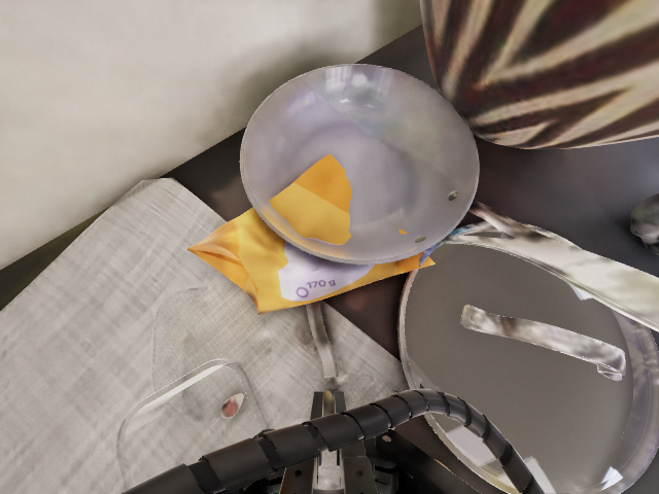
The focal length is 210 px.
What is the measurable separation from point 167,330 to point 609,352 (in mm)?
324

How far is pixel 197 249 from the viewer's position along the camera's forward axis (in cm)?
15.5

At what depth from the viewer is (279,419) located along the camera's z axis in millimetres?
168

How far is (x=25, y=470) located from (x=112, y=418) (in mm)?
66

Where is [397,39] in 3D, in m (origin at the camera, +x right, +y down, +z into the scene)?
(0.097, -0.293, 0.296)

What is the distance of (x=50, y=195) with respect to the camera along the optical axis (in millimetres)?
190

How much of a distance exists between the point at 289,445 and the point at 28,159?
0.908 ft

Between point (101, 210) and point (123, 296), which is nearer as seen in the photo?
point (123, 296)

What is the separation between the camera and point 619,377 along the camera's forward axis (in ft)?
0.509

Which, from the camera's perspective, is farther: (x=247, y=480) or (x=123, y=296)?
(x=123, y=296)

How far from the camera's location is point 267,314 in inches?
7.48

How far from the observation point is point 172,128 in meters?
0.210

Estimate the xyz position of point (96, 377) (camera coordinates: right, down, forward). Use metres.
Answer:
(-0.196, 0.110, 0.176)

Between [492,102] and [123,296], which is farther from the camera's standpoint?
[123,296]

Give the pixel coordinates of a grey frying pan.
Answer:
(424,141)

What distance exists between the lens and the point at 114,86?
6.42 inches

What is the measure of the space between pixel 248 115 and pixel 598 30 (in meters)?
0.273

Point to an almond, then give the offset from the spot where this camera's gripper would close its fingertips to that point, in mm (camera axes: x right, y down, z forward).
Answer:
[234,402], offset (-73, 3, 7)

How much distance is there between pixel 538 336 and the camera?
0.137m
